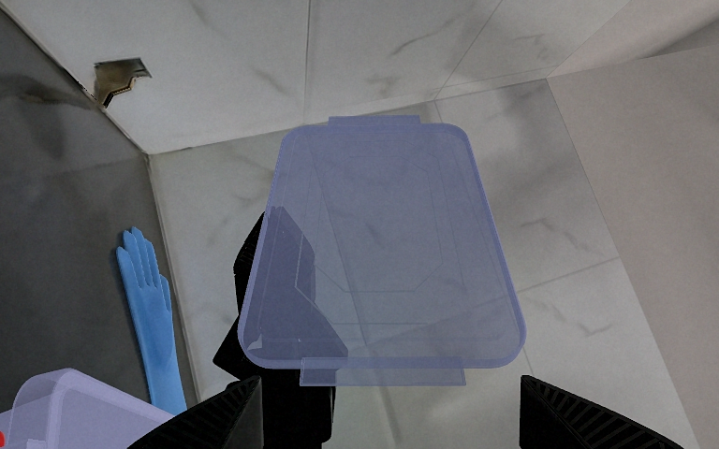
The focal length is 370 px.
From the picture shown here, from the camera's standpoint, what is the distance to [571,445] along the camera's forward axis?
101 millimetres

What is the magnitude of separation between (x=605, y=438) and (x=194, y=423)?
11.5 cm

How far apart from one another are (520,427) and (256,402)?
0.307 ft

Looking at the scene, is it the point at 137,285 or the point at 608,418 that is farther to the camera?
the point at 137,285

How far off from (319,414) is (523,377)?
0.592 feet

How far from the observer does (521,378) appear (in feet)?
0.432

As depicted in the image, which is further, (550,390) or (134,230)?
(134,230)

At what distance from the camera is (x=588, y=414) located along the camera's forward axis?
0.365 feet

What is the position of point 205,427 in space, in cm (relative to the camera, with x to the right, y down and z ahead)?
(-4.4, 5.8, 10.6)

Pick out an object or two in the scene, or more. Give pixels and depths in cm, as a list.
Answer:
- blue glove (132, 261): 49.0 cm
- plastic box lid (365, 199): 24.8 cm

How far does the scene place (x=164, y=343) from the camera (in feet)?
1.688

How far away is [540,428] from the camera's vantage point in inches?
4.66

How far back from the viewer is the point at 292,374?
27.4 centimetres

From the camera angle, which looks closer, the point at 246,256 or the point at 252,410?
the point at 252,410

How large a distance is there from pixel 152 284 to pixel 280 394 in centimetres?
35.5

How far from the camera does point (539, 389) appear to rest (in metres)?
0.123

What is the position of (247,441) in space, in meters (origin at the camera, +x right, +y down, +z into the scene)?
(-0.035, 0.068, 0.116)

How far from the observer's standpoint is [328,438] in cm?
27.2
